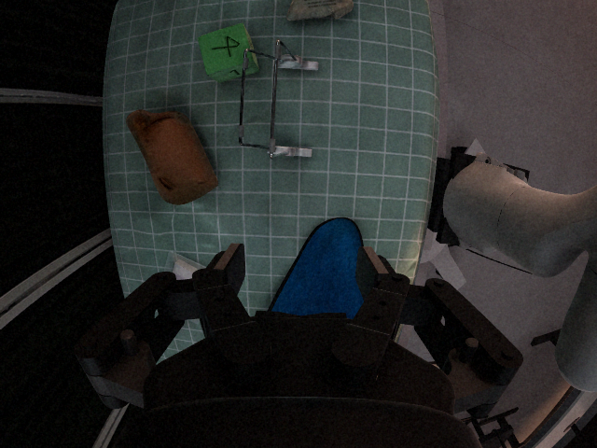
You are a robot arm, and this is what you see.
Is the closest approach of the TCP's axis to the metal wire rack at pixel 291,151 within 4 cm? Return a boolean.

false

how far is the green cube off the gripper centerline, left or right?

About 11.9 cm left, I think.

Tell me how far the end effector's fingertips are from the spot at pixel 566,240.

Roughly 28.3 cm.

How far apart are the jaw tips and the spot at pixel 545,241?

Distance is 28.1 cm.

How far above or below the gripper's pointing line does the green cube sit in the in-hand camera?

Target offset 19.5 cm up.

